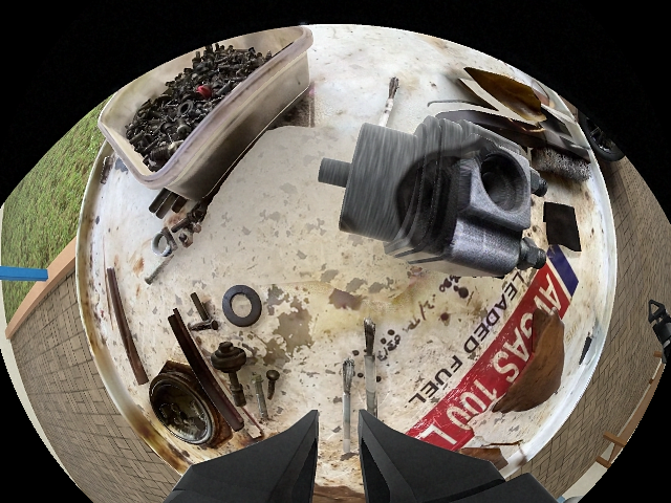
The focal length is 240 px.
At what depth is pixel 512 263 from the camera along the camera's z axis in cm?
7.3

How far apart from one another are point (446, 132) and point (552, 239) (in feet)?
0.558

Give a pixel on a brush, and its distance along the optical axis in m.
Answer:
(393,86), 0.163 m

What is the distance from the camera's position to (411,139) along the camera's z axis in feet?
0.279

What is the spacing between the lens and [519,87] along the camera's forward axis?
0.139 meters

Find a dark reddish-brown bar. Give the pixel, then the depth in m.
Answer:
[194,361], 0.141 m

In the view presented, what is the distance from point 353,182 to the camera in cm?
8.3

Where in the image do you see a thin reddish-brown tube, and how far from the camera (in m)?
[122, 320], 0.144 m

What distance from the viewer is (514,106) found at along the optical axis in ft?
0.480

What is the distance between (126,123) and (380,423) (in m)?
0.289

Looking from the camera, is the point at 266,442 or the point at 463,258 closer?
the point at 266,442

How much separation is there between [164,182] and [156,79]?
5.60 inches

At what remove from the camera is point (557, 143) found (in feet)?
0.476

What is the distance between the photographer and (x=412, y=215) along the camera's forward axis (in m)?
0.079

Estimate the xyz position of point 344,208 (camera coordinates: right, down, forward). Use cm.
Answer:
(0.3, -1.6, 8.9)

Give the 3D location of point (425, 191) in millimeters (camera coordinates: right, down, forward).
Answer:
(30, -20, 76)

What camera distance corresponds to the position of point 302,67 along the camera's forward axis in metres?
0.139

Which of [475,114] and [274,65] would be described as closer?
[274,65]

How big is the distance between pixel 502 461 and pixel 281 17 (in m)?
0.304

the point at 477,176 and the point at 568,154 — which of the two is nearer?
the point at 477,176
